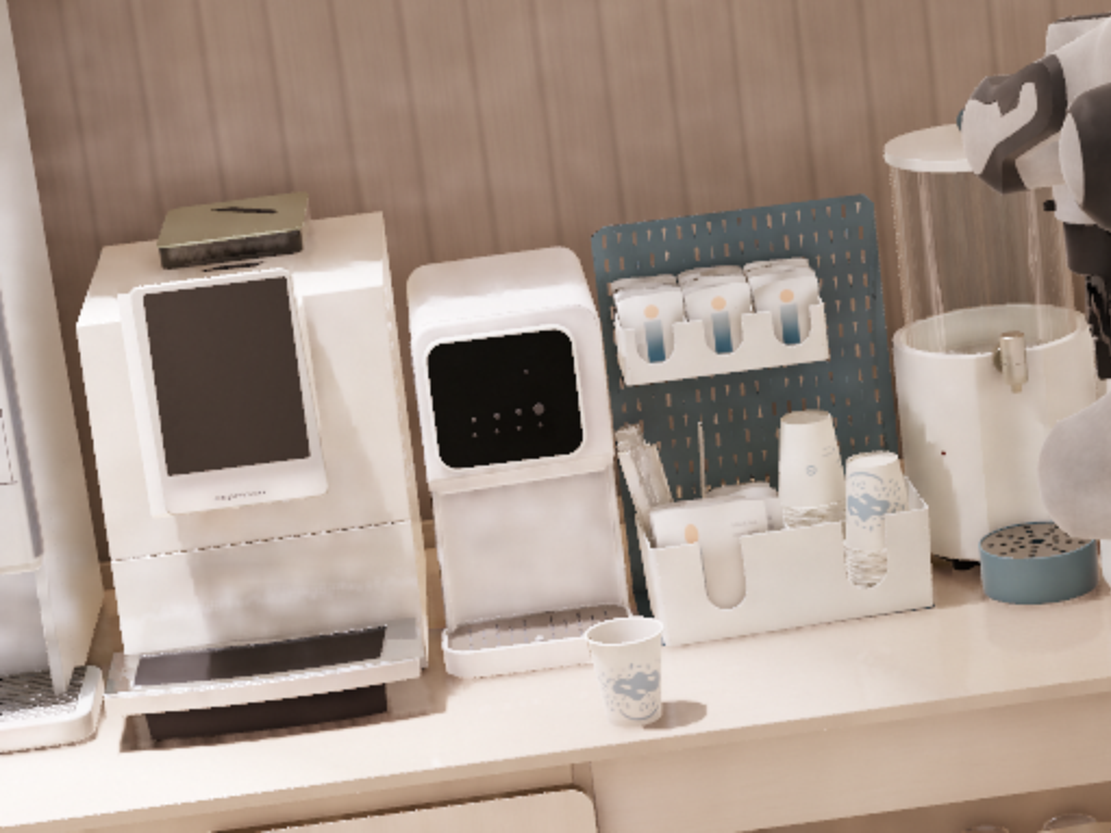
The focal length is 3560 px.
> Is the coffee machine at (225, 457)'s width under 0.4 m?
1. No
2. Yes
2
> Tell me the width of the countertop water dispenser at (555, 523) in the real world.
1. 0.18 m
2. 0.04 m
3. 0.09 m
1
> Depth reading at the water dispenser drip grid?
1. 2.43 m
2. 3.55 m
2
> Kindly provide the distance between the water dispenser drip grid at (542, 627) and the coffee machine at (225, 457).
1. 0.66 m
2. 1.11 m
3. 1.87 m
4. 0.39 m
4
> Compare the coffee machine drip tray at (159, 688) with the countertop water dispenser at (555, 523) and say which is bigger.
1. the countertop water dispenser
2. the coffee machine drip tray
1
